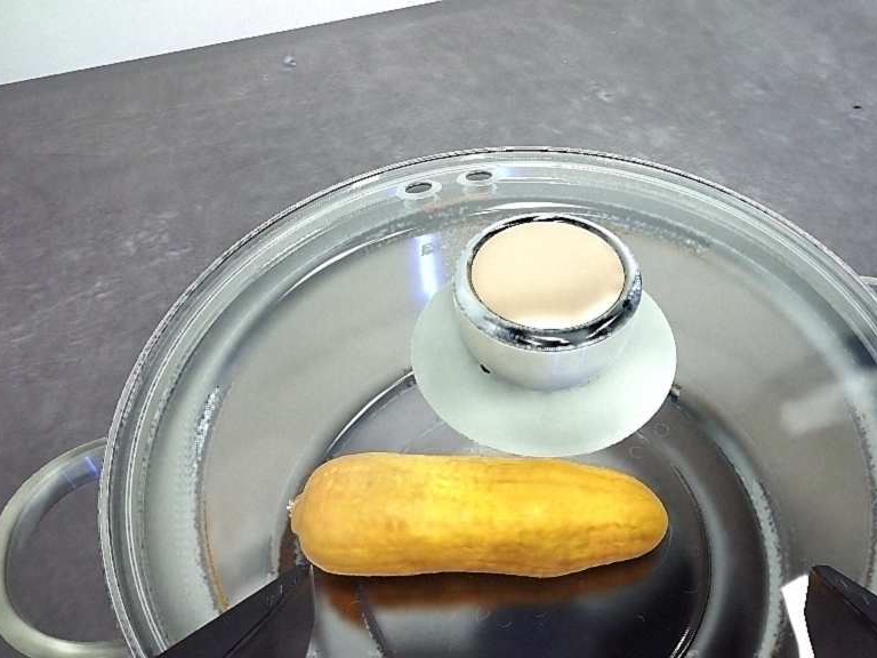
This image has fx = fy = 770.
Forward gap along the gripper's axis between gripper tips and the point at x=223, y=261? Answer: 139 mm
Give the horizontal offset in the image from the fingertips to the grey-green pot near x=3, y=578. Answer: left 143 mm
The grey-green pot near x=3, y=578: still ahead of the fingertips after they advance 100 mm in the direction they face? Answer: no
Move the end effector until it points at the point at x=223, y=261 — how far in each direction, sideways and vertical? Answer: left 107 mm and up 32 mm
Determine whether the gripper is lined up with the point at x=590, y=328 to a tolerance of 50 mm. Answer: yes
Along the gripper's axis, how far is the point at x=590, y=328 ahead of the jaws? Answer: 54 mm
What's the end-effector-frame vertical offset between the gripper's line and the point at x=557, y=359? Answer: up 25 mm
